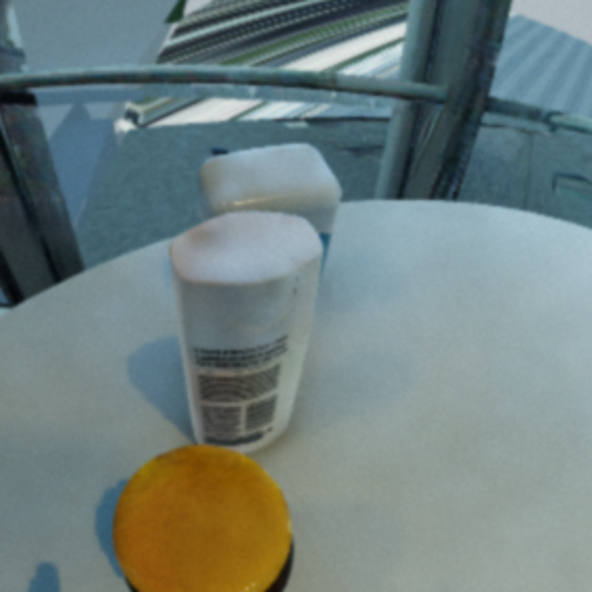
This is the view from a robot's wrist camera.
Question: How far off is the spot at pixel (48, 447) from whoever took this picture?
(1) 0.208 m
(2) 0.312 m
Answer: 1

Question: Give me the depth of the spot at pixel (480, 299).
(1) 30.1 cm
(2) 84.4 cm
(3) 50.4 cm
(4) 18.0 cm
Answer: 1

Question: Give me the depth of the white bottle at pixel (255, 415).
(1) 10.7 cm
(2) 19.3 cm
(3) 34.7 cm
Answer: 2

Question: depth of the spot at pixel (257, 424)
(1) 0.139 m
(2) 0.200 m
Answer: 2

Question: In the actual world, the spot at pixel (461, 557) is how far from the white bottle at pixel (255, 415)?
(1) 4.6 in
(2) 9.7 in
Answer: 1

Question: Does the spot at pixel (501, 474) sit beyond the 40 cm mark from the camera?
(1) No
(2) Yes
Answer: 1

